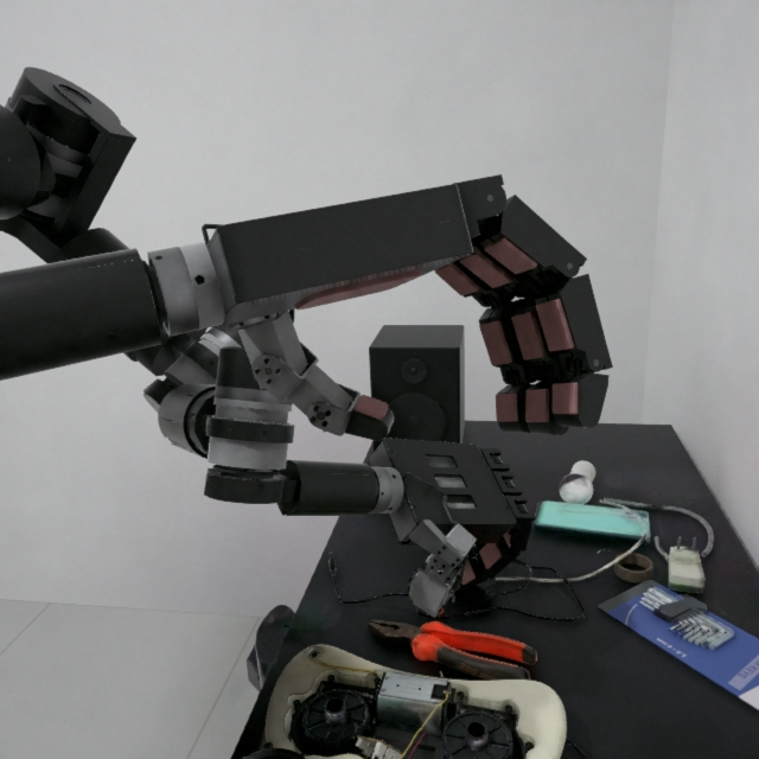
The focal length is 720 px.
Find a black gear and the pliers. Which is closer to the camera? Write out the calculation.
Black gear: pixel (333, 718), depth: about 69.2 cm
Pliers: pixel (441, 638), depth: about 85.6 cm
Depths: 69.2 < 85.6
Closer to the camera: black gear
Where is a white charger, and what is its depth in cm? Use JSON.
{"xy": [688, 563], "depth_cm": 96.2}
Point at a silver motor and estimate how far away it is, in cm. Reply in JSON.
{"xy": [419, 693], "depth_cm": 70.3}
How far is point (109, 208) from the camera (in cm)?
191.8
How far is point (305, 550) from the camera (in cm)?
215.7
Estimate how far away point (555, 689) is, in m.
0.786
